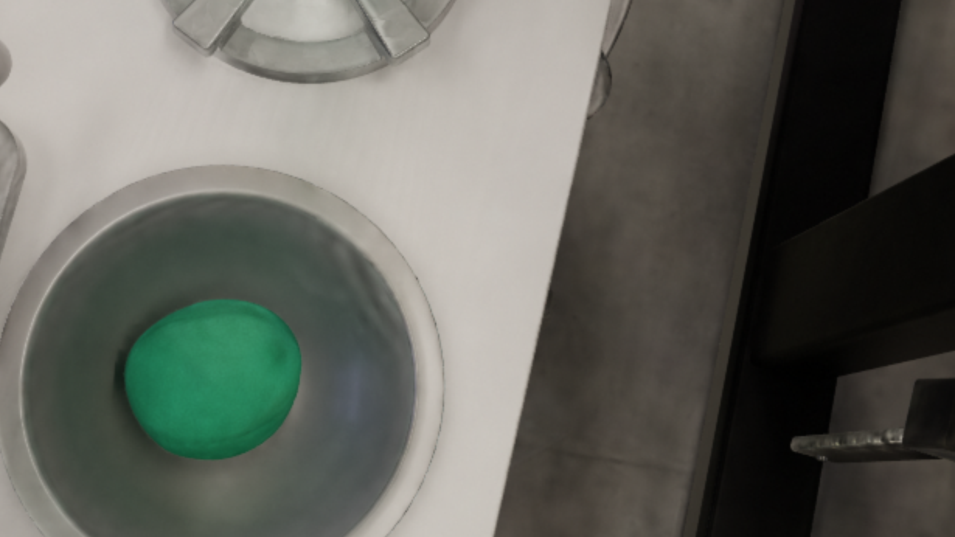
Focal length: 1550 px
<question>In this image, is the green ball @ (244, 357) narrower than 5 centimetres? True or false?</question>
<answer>False.</answer>
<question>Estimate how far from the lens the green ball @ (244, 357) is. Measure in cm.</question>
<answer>58.4 centimetres.</answer>
